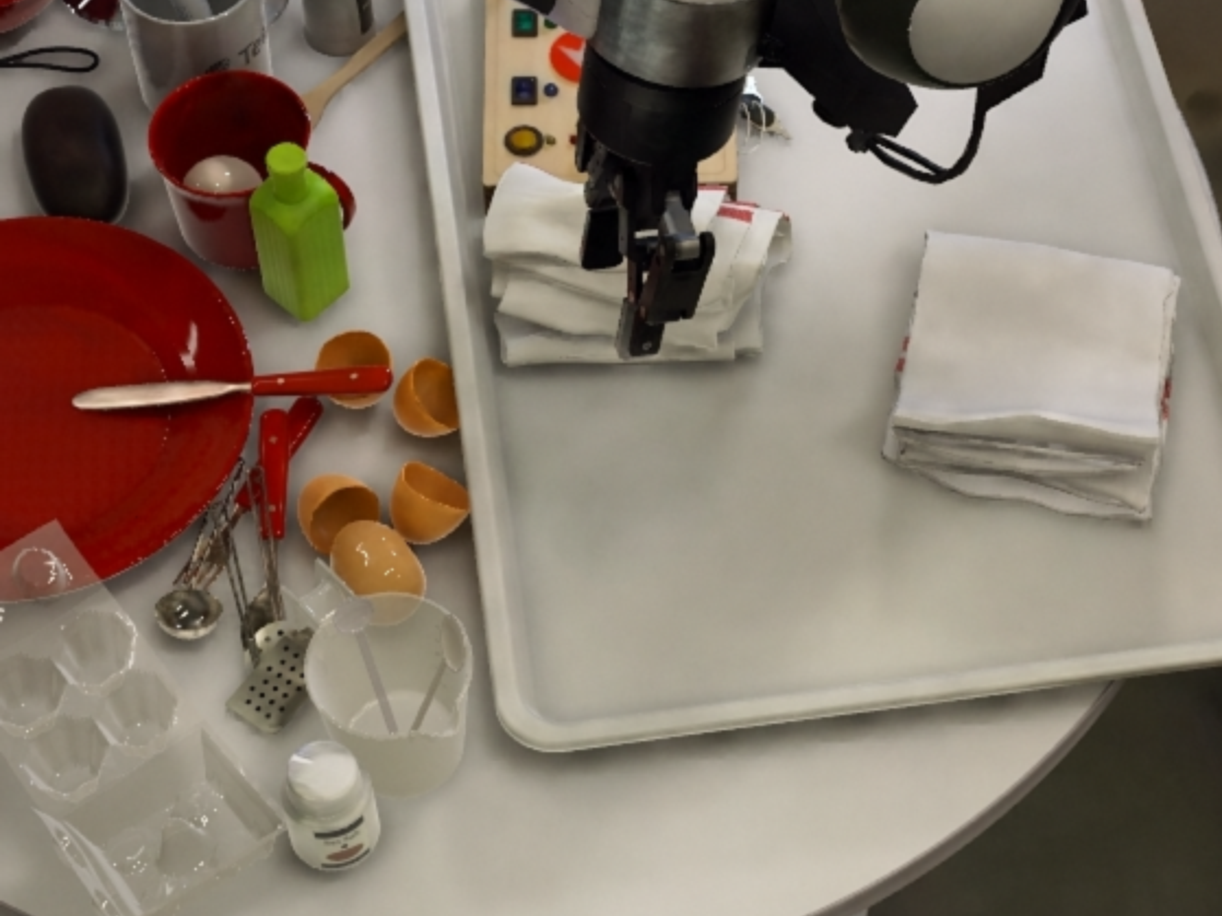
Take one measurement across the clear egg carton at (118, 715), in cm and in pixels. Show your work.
Physical span ≈ 9.3 cm
Edge pixels: (25, 788), (170, 675)
Span in the image = √((170 − 25)² + (788 − 675)²) = 184 px
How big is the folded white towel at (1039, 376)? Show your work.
Physical span ≈ 15.2 cm
Edge pixels: (903, 352), (1169, 400)
Span in the image = √((1169 − 903)² + (400 − 352)²) = 270 px
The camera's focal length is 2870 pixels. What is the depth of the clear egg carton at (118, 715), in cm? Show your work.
Depth = focal length × physical span ÷ span in the image = 2870 × 9.3 ÷ 184 = 145.1 cm
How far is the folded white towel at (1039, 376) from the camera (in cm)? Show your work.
Depth = focal length × physical span ÷ span in the image = 2870 × 15.2 ÷ 270 = 161.6 cm
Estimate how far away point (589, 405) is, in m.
1.621
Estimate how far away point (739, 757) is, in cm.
150.4
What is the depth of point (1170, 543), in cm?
157.7
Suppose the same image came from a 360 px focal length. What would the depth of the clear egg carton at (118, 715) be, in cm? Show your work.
Depth = focal length × physical span ÷ span in the image = 360 × 9.3 ÷ 184 = 18.2 cm
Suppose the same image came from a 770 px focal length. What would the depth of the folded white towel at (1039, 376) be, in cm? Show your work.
Depth = focal length × physical span ÷ span in the image = 770 × 15.2 ÷ 270 = 43.3 cm
